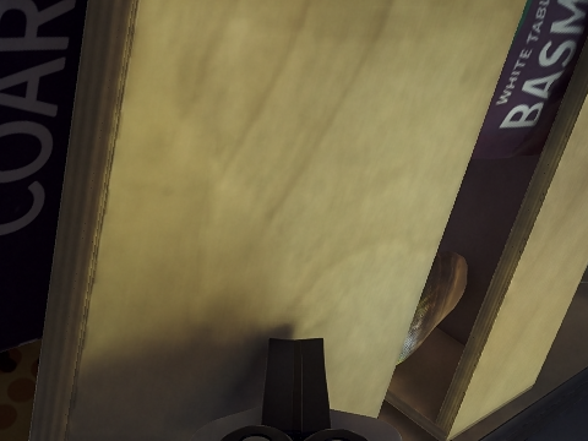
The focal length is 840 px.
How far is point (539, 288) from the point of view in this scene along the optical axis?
470mm

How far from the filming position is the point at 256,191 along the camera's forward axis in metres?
0.145

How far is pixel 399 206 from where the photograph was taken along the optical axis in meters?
0.184

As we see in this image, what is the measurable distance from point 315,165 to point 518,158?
387 mm

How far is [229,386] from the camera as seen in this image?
0.169m

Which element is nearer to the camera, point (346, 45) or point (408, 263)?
point (346, 45)

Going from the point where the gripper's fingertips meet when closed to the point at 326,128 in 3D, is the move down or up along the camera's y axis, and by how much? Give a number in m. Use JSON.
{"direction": "up", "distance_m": 0.050}

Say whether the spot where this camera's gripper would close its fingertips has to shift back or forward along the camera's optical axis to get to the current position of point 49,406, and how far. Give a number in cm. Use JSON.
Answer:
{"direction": "back", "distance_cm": 3.2}

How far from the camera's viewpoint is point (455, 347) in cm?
56.1

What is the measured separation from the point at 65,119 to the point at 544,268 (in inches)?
13.90

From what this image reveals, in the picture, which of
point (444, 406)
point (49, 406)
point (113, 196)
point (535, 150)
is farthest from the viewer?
point (444, 406)

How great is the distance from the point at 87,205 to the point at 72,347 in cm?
2.5

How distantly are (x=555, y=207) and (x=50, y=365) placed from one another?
1.111 feet

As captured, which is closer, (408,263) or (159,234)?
(159,234)

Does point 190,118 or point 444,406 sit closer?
point 190,118

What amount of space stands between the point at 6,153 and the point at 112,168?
4.5cm

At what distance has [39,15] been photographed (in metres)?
0.144

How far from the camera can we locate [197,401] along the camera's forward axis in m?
0.163

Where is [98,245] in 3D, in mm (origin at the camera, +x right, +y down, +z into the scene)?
(-29, 4, 124)

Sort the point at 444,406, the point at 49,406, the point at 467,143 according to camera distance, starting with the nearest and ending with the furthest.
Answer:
the point at 49,406 → the point at 467,143 → the point at 444,406

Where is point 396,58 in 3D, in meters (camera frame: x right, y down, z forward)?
(0.019, -0.030, 0.157)

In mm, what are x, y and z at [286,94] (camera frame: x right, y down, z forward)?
(-1, -21, 139)

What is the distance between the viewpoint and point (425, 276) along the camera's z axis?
211 millimetres

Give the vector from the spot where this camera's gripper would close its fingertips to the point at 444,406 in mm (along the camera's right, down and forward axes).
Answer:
(84, 71, 302)

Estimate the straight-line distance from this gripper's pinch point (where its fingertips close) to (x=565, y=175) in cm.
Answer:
28.4

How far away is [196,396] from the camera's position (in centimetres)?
16.2

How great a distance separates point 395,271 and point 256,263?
2.05 inches
